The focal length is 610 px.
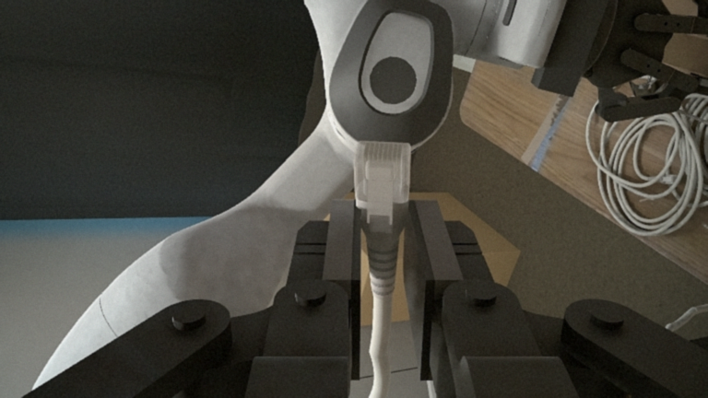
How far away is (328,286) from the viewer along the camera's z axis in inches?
4.02

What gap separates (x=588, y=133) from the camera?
86.7 centimetres

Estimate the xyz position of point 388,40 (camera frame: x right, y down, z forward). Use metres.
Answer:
(0.024, -0.109, 0.422)

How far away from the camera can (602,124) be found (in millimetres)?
865

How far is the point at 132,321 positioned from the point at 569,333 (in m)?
0.384

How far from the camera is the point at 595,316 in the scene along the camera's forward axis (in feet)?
0.301

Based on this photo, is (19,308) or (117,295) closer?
(117,295)

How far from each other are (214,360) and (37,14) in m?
1.978

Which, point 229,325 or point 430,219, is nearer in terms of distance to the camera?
point 229,325

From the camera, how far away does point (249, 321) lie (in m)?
0.102

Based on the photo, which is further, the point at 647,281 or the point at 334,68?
the point at 647,281

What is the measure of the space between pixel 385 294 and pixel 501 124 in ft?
3.044

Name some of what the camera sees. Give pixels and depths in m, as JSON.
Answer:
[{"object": "white cable", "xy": [380, 160], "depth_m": 0.123}]

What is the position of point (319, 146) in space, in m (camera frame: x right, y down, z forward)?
(-0.031, -0.048, 0.552)

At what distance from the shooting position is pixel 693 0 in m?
0.475

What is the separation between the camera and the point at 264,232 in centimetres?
52.0

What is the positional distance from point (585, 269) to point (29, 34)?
1815 mm

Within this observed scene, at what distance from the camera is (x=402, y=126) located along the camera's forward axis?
0.432 meters
